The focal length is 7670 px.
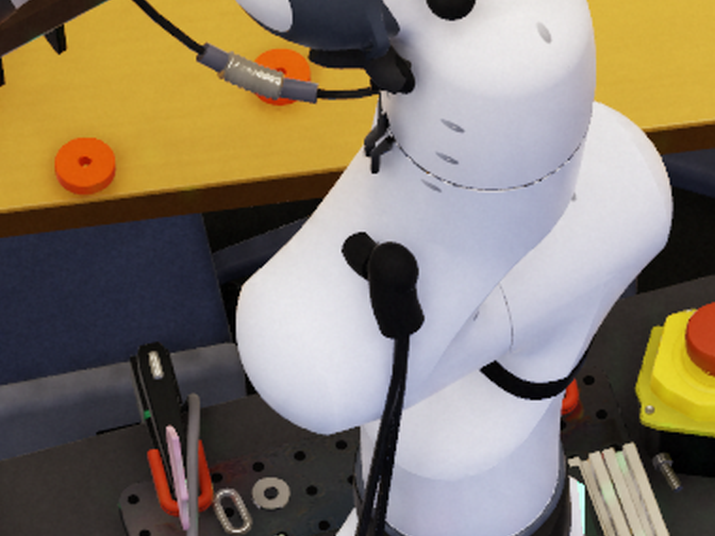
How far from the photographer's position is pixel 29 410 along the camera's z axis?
542.4cm

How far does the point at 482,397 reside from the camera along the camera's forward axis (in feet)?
13.732

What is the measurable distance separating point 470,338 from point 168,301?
1406 millimetres

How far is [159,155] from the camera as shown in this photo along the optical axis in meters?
4.554

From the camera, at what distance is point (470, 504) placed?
4.220 meters

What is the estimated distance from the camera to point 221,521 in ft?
14.688

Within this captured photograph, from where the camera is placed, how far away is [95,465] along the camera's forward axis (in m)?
4.523

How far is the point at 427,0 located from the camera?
3.832 metres

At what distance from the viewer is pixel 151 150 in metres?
4.557

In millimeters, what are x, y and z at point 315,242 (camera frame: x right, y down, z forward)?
(-22, -13, 4057)

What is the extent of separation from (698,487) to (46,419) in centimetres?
102.6

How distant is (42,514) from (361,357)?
0.499 m

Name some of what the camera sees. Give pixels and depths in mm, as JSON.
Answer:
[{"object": "emergency stop button", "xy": [698, 376], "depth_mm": 4464}]

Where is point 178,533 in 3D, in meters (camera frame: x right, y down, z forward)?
(-0.105, 0.155, 4.479)
